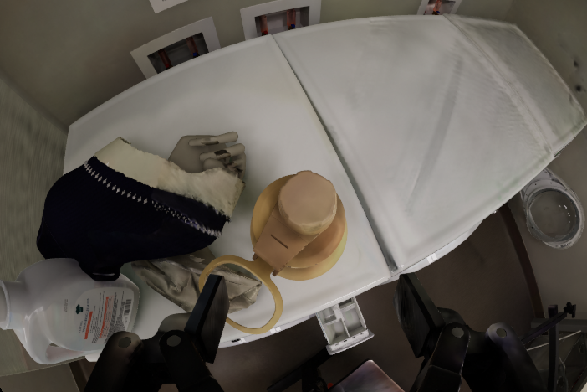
sideways and vertical correction to aim the gripper at the translucent white detergent jug at 64,301? In centimeters, please.

31.0 centimetres to the left, then 11.3 centimetres down.

need to line up on pixel 232,310, how much each way
In centimeters, please.

11.7 centimetres to the left, then 22.4 centimetres down.

Find the offset of pixel 81,182 from the fingertip point, expressed in the gripper frame. In centimeters, please.

33.0 centimetres to the left, then 1.0 centimetres up, then 15.2 centimetres forward.

